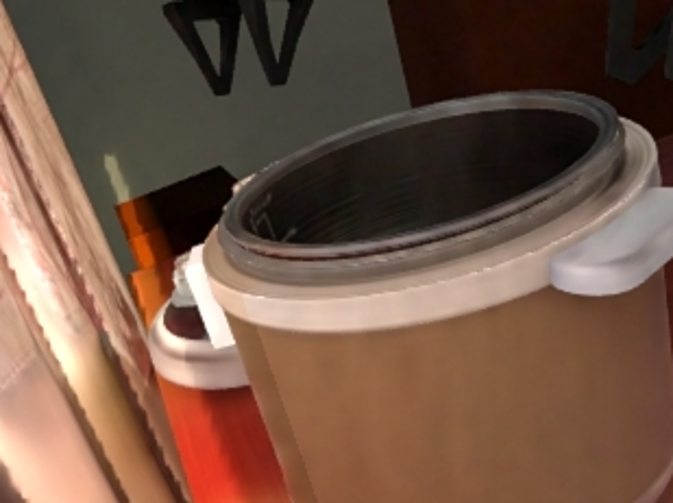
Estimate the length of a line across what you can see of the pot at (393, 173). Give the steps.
Physical size: about 22.9 cm
Edges: (224, 225), (618, 127)
Size in pixels = sqrt((618 - 224)^2 + (225 - 127)^2) = 406 px
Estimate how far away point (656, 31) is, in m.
0.366
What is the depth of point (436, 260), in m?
0.382
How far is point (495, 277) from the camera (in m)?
0.367
